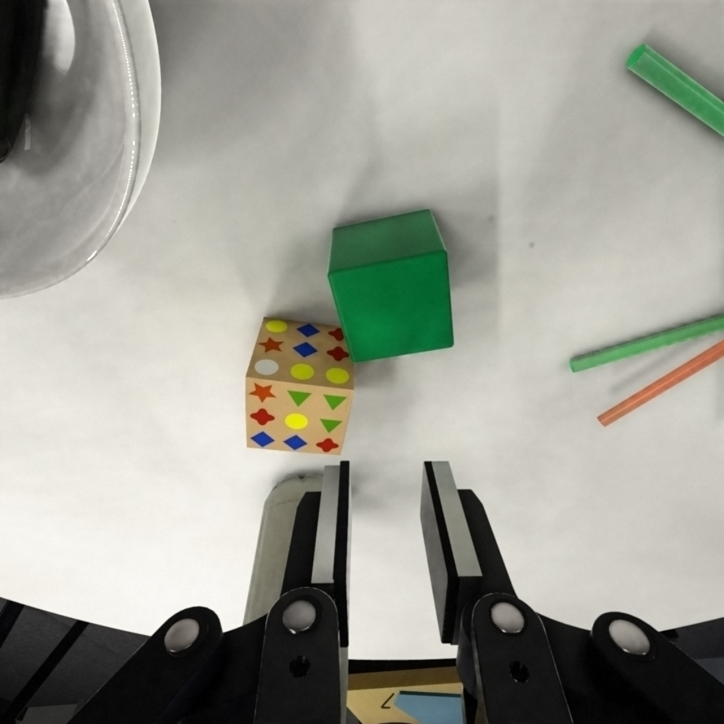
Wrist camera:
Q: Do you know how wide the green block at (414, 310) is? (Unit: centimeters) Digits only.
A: 4.9
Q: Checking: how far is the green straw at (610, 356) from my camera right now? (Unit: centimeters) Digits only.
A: 25.8
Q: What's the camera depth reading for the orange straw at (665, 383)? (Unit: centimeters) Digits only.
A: 24.7
